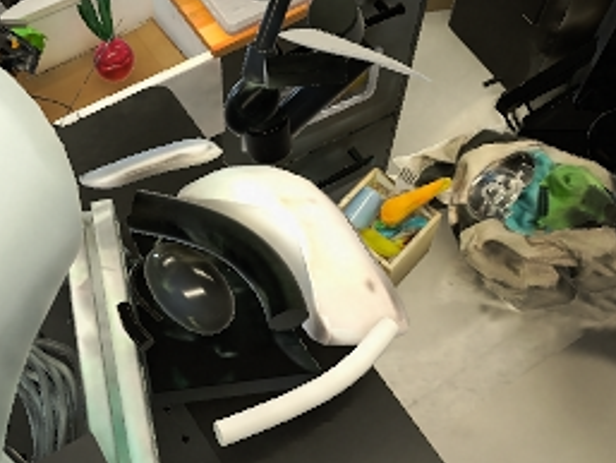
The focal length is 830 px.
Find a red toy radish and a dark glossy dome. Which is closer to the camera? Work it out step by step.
Red toy radish: pixel (111, 63), depth ≈ 100.6 cm
Dark glossy dome: pixel (185, 277), depth ≈ 57.3 cm
Comparison: 57.3 < 100.6
Closer: dark glossy dome
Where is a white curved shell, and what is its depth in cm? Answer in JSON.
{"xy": [317, 253], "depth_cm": 56.9}
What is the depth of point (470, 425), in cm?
132.2
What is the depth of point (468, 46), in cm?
167.7
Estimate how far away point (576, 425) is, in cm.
132.4
